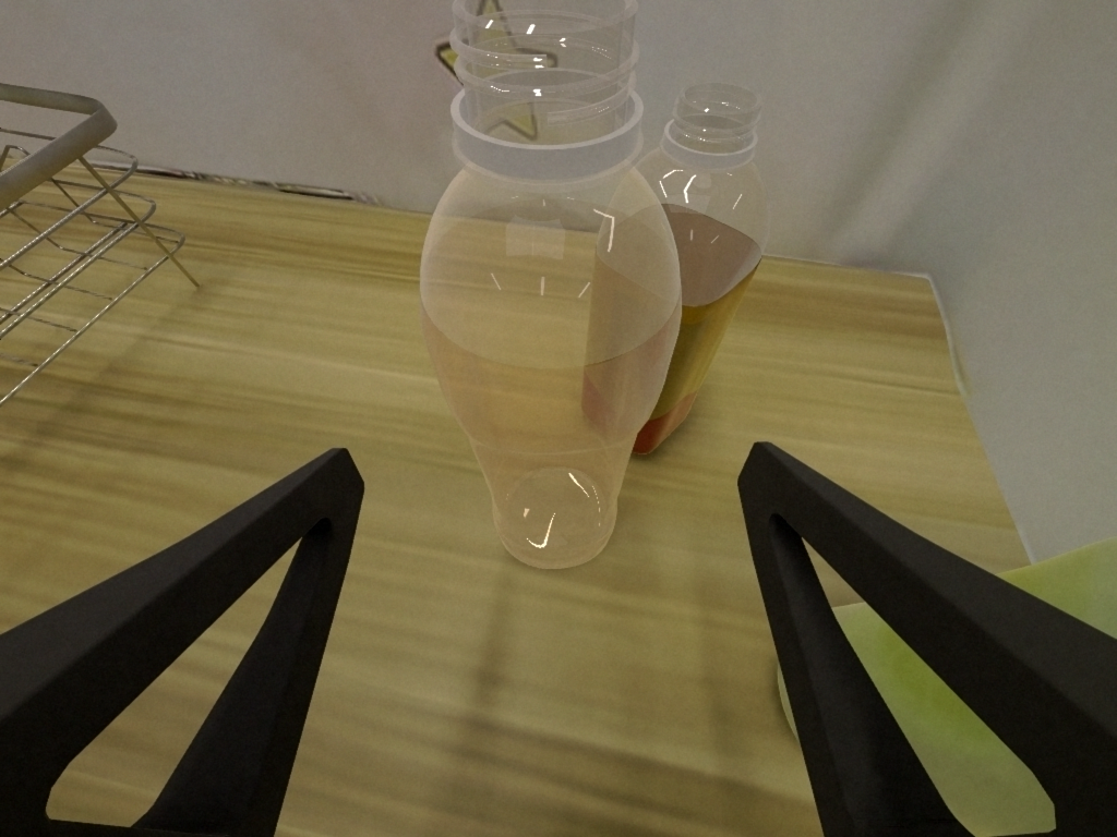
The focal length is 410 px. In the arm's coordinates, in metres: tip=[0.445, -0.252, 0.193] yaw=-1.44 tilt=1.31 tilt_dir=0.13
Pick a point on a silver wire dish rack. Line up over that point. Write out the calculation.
Silver wire dish rack: at (69, 143)
Where the gripper would land: (553, 584)
Offset right in the picture ≈ -0.273 m
Offset up in the picture ≈ 0.214 m
Picture right, in the arm's axes = (cos(yaw), sin(yaw)) = (cos(-1.44), sin(-1.44)) = (0.130, -0.991)
Picture up, in the arm's axes = (-sin(yaw), cos(yaw)) = (0.991, 0.130)
Move = offset right × picture right + offset up × picture up = -0.273 × (0.130, -0.991) + 0.214 × (0.991, 0.130) = (0.177, 0.298) m
Goal = tip + move = (0.445, -0.252) + (0.177, 0.298) = (0.622, 0.046) m
Length of the move = √(0.177² + 0.298²) = 0.347 m
Lined up before moving (within 0.02 m)? 0.347 ≥ 0.02, so no
